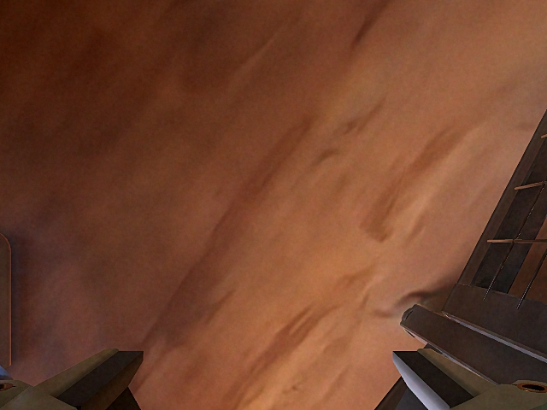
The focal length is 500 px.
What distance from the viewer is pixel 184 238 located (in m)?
0.463

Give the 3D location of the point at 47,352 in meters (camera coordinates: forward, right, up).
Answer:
(0.454, -0.206, -0.134)

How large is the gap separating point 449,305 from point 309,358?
171mm

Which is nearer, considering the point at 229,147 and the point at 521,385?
the point at 521,385

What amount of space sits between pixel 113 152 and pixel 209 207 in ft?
0.345

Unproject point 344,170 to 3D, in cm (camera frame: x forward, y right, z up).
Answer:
(47.0, 6.6, 3.3)

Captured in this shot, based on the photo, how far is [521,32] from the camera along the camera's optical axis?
1.579 feet

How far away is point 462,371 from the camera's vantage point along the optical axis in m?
0.126

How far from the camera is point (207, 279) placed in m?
0.461

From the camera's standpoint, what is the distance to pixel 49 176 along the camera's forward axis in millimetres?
466

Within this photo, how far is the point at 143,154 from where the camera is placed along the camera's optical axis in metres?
0.468

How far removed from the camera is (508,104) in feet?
1.561

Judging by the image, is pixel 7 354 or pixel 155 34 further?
pixel 155 34

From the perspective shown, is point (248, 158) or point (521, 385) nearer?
point (521, 385)

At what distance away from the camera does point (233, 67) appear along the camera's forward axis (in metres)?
0.475

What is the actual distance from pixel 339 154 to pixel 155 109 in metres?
0.180

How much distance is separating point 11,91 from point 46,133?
0.173 feet
